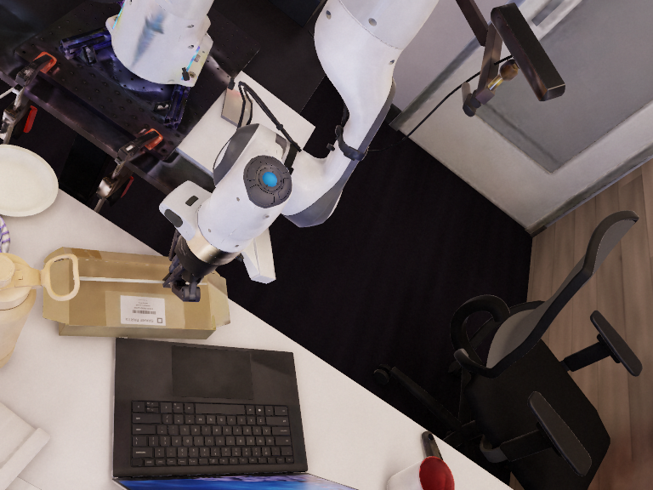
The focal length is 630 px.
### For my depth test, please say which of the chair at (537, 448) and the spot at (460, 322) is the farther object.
spot at (460, 322)

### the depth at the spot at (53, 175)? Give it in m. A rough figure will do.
1.1

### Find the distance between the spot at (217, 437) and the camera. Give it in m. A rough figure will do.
1.1

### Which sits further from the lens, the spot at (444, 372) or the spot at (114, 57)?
spot at (444, 372)

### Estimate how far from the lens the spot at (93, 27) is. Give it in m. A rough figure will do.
1.2

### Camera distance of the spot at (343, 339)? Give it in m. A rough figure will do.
2.3

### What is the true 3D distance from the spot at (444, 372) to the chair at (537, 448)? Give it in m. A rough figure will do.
0.8

